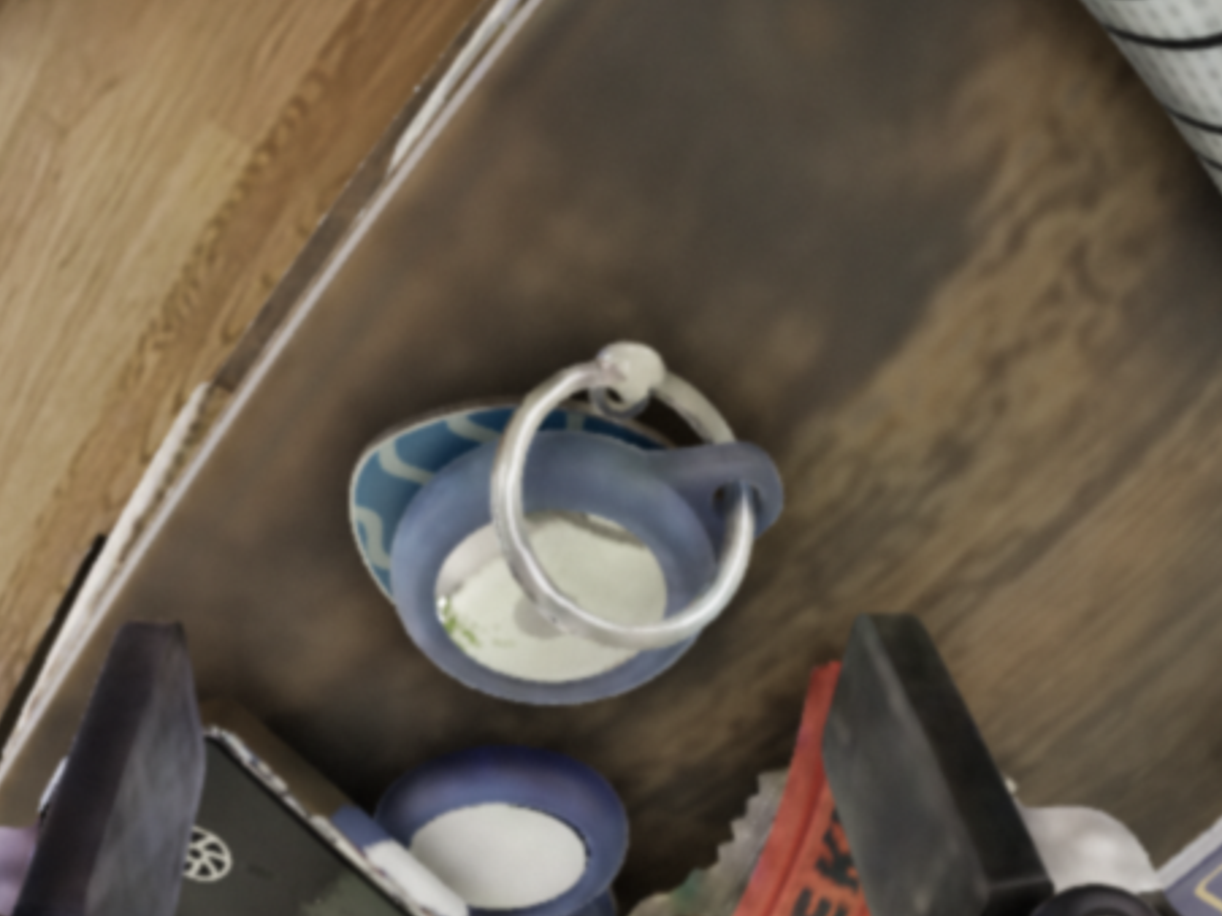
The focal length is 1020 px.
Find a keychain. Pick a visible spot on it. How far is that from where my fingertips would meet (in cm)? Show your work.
Where the fingertips would meet: at (526, 649), depth ≈ 10.8 cm
Keychain: at (527, 556), depth ≈ 9.6 cm
Ahead = object depth − fingertip depth = 9.6 − 10.8 = -1.2 cm
Right of the fingertips ≈ -0.1 cm
Down from the fingertips ≈ -1.1 cm
Distance = √(ahead² + right² + down²) = √((-1.2)² + (-0.1)² + (-1.1)²) = 1.6 cm
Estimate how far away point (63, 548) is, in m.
1.046
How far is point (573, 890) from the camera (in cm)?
14.4
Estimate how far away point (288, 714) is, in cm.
13.6
